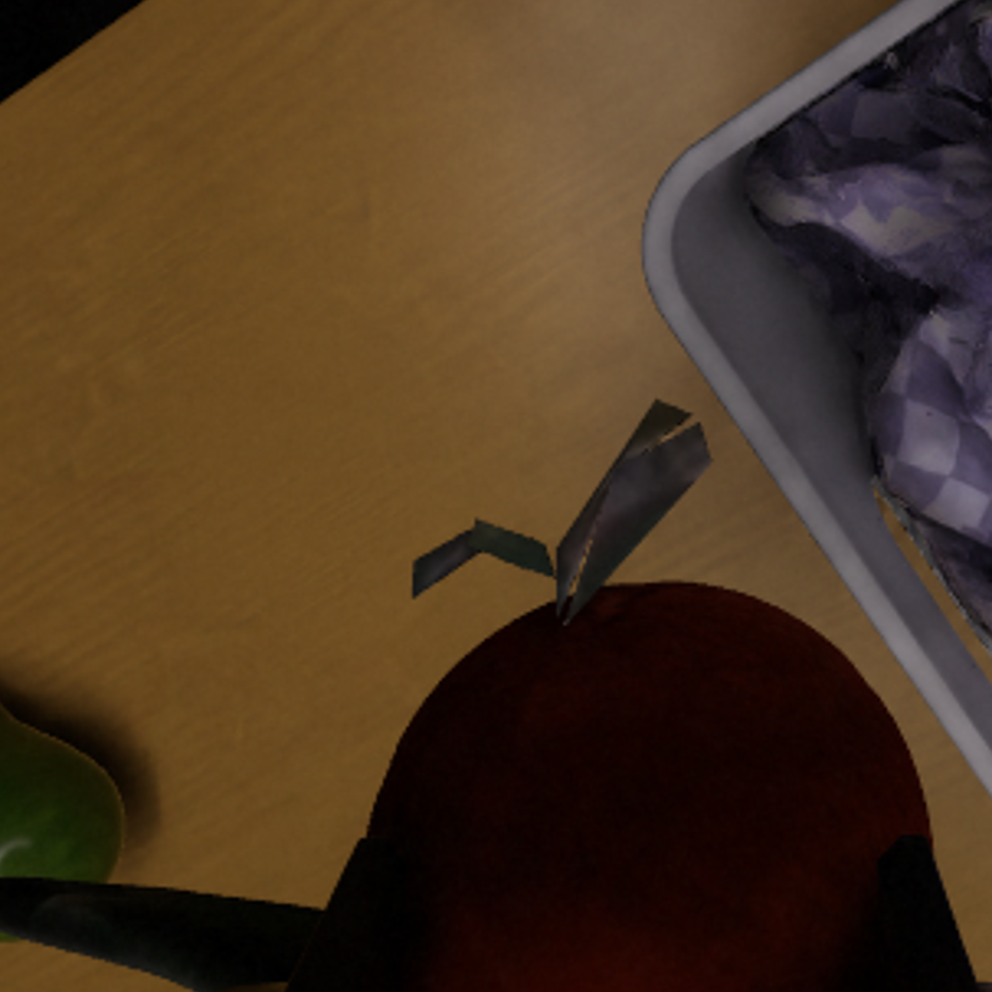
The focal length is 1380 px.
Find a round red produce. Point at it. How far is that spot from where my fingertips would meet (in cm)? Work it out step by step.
Where the fingertips would meet: pixel (646, 894), depth ~ 17.3 cm
Round red produce: pixel (669, 849), depth ~ 15.0 cm
Forward = object depth - fingertip depth = 15.0 - 17.3 = -2.3 cm
Right of the fingertips ~ 0.3 cm
Down from the fingertips ~ -1.4 cm
Distance = sqrt(forward**2 + right**2 + down**2) = sqrt((-2.3)**2 + 0.3**2 + (-1.4)**2) = 2.7 cm
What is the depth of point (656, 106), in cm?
44.4
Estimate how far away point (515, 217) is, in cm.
45.8
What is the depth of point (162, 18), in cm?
45.5
